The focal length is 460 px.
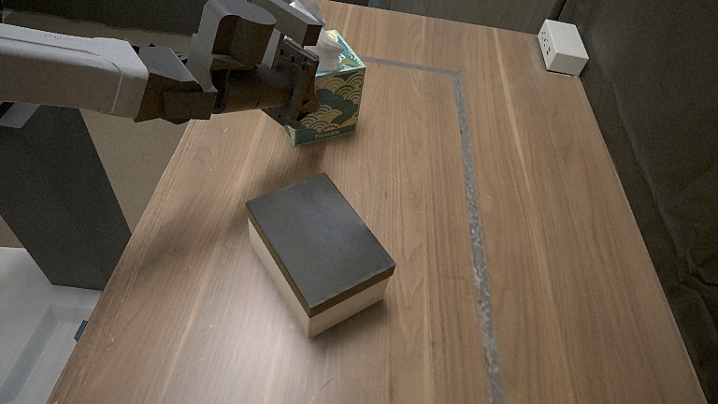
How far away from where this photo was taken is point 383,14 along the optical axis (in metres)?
1.073

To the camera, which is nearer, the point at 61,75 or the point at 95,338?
the point at 61,75

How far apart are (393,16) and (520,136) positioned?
1.444 feet

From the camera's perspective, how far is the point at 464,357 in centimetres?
55.6

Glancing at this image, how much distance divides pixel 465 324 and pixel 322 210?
0.755ft

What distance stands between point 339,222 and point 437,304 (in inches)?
6.66

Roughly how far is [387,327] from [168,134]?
1.696 m

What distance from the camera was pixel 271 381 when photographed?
20.12 inches

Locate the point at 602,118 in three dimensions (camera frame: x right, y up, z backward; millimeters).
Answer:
(465, 160, -887)

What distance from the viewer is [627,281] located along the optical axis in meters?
0.660

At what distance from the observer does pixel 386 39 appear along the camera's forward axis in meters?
1.002

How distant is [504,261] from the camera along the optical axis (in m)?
0.656

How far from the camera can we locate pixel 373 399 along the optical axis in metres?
0.512

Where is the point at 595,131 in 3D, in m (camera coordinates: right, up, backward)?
(0.450, 0.134, -0.881)

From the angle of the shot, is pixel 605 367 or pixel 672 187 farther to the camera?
pixel 672 187

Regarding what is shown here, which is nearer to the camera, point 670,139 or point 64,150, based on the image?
point 670,139

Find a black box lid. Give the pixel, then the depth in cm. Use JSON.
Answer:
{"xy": [319, 218], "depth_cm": 56.2}

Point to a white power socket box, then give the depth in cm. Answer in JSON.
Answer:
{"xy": [572, 58], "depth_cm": 96.7}

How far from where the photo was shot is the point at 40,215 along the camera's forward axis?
87.9 cm
